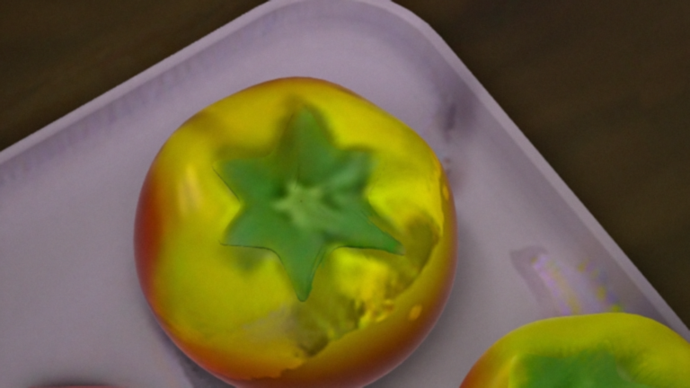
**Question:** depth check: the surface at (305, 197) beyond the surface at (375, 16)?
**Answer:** no

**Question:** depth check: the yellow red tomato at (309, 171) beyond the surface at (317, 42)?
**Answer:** no

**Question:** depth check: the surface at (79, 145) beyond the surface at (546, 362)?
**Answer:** yes

